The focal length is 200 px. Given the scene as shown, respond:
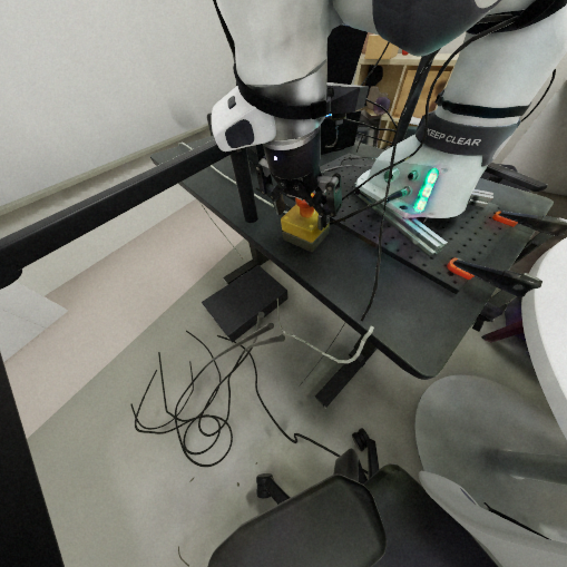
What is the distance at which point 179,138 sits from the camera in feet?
5.168

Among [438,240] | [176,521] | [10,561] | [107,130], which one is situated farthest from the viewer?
[107,130]

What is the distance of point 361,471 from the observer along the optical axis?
47.5 centimetres

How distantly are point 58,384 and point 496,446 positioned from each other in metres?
1.915

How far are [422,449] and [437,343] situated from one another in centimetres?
80.9

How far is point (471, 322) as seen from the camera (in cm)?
29.6

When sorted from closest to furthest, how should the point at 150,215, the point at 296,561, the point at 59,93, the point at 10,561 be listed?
the point at 10,561, the point at 296,561, the point at 59,93, the point at 150,215

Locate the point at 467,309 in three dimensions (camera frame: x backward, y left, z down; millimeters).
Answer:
(-309, -287, 39)

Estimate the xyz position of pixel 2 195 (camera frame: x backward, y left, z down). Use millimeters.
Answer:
(-1020, 1428, -451)

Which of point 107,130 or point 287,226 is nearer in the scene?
point 287,226

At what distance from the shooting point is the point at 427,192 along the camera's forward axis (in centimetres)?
35.3

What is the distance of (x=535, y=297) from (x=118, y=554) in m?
1.330

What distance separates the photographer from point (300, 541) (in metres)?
0.263

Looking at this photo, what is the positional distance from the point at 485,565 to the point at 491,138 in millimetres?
686

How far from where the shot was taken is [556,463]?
56.7 cm

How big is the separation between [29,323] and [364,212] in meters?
1.734

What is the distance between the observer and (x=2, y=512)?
0.064m

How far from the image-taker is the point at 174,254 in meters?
1.507

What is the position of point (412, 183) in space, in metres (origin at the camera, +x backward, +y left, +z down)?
(-0.373, -0.245, -0.190)

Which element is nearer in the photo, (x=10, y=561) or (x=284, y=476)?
(x=10, y=561)

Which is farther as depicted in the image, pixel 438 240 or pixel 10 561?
pixel 438 240

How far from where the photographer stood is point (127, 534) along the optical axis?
2.249 feet

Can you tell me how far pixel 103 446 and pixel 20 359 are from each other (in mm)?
745
